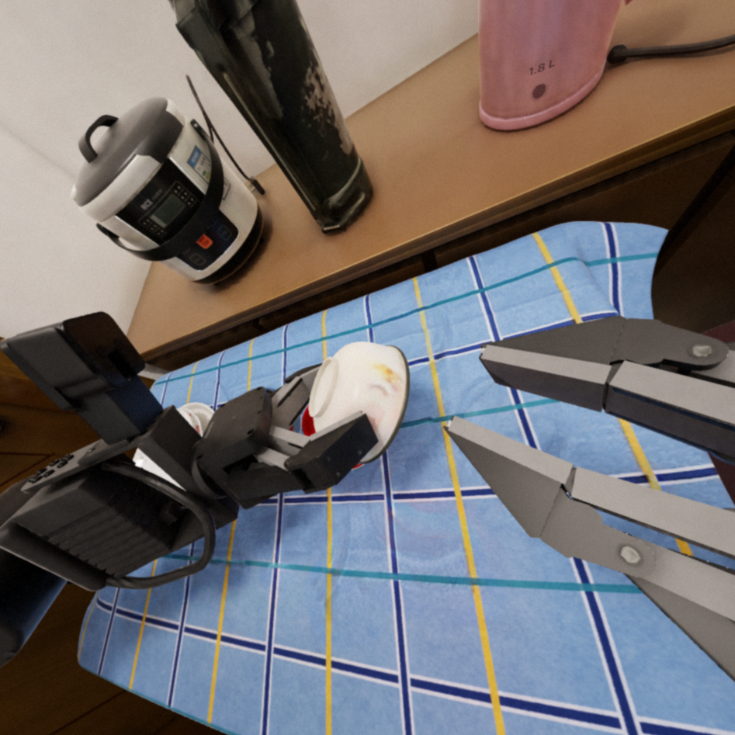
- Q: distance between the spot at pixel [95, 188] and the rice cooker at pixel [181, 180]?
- 10.2 cm.
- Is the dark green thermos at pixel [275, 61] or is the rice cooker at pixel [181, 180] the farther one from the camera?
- The rice cooker.
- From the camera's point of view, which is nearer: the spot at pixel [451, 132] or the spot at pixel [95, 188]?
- The spot at pixel [95, 188].
